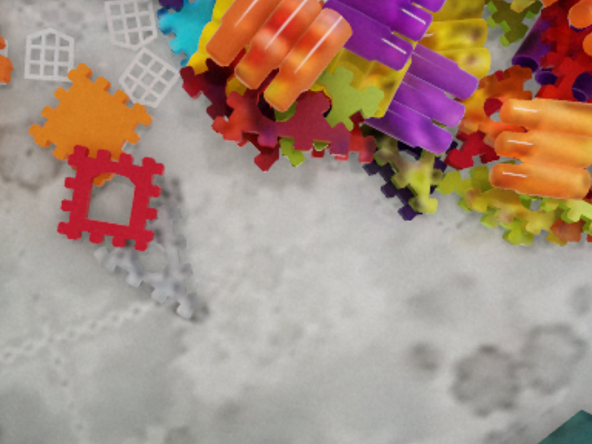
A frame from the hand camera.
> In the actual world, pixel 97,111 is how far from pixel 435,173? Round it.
~17 centimeters
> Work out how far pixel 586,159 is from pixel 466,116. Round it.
~6 centimeters
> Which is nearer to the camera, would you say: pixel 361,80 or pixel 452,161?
pixel 361,80
